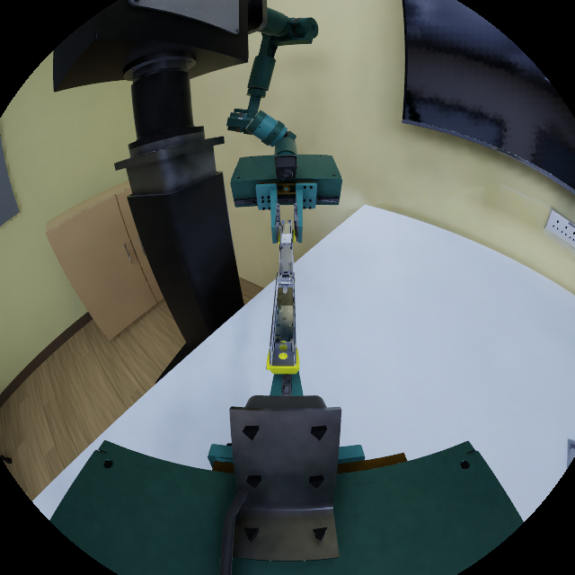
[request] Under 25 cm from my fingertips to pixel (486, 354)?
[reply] No.
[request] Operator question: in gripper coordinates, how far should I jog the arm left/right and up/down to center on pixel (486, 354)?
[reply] 38.1 cm to the right; 10.8 cm down.
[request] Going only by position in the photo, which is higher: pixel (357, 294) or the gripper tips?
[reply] Pixel (357, 294).
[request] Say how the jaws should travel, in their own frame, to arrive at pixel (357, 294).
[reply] 14.2 cm to the right; 3.5 cm down; 30.6 cm forward.
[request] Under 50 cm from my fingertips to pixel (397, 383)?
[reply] Yes.
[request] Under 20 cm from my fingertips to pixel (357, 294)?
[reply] No.
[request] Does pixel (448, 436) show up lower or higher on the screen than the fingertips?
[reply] Lower.
